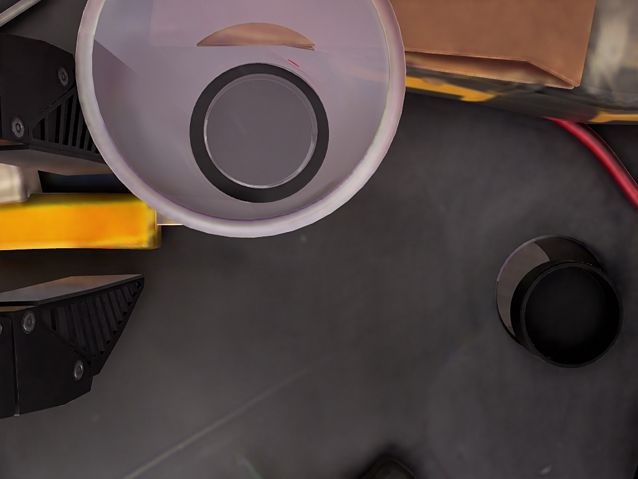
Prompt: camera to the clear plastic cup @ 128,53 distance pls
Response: Depth: 5.3 inches.

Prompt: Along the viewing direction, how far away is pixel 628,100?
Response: Pixel 628,100 sits about 7.5 inches away.

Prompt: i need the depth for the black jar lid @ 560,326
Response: It's about 8.9 inches away.

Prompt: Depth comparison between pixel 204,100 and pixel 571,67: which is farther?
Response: That's pixel 204,100.

